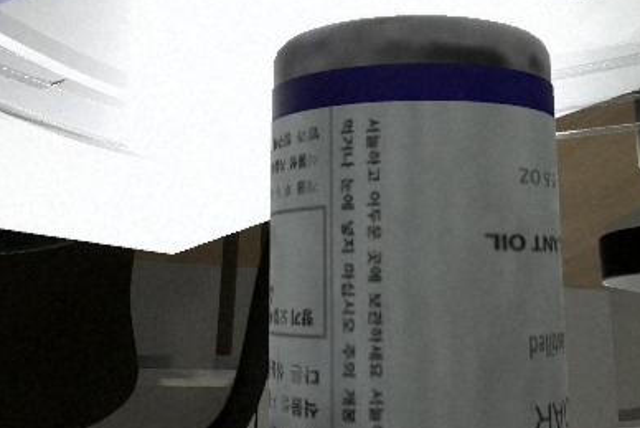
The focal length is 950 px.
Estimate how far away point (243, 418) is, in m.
1.474
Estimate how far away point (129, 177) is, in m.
0.425
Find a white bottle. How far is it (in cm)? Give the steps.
Location: (432, 121)
Edges: (270, 260), (562, 260)
Span in the image = 562 - 270 = 292 px
Actual span: about 2.2 cm
Distance = focal length * actual span / span in the image = 950 * 2.2 / 292 = 7.2 cm
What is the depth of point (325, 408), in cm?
6.7
